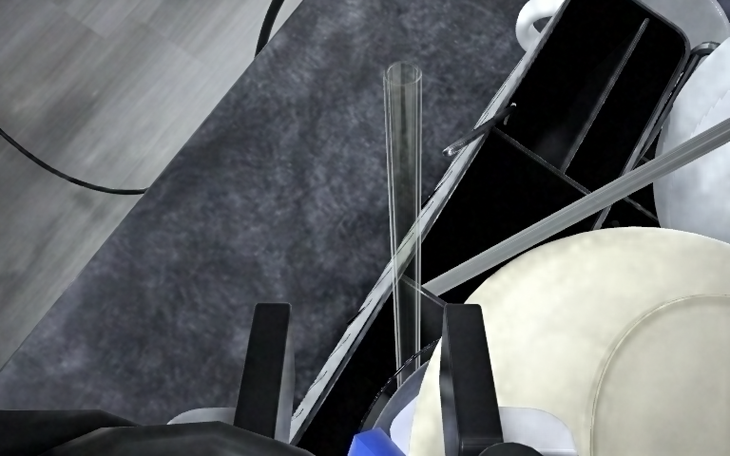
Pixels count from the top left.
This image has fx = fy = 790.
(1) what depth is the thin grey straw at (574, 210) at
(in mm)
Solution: 322 mm.
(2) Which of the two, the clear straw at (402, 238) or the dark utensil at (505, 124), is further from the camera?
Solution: The dark utensil.
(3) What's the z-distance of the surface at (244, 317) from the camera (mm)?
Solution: 434 mm.
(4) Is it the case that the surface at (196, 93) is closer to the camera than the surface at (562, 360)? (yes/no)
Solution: No.
